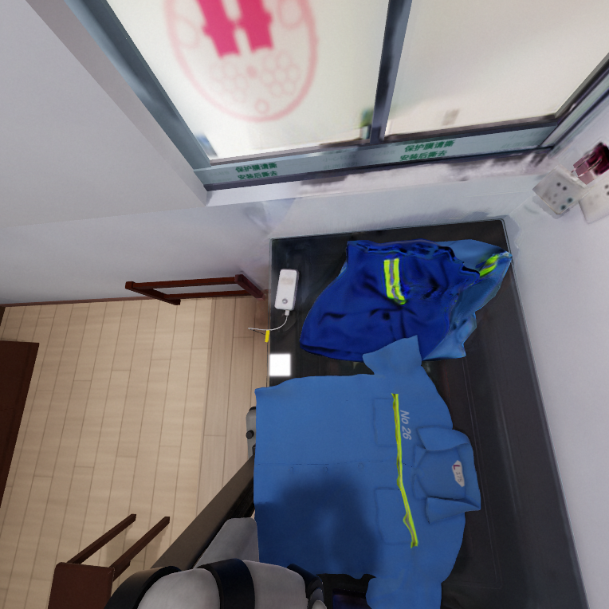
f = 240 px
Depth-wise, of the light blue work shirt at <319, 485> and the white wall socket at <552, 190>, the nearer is the white wall socket.
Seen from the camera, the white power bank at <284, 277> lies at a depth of 90.7 cm.
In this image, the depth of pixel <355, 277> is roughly 86.4 cm.
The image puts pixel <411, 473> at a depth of 73.1 cm.
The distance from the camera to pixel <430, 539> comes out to 69.1 cm.
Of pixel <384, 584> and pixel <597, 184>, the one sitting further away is pixel <384, 584>.
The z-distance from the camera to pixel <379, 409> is 78.0 cm.
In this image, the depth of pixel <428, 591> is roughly 65.9 cm.
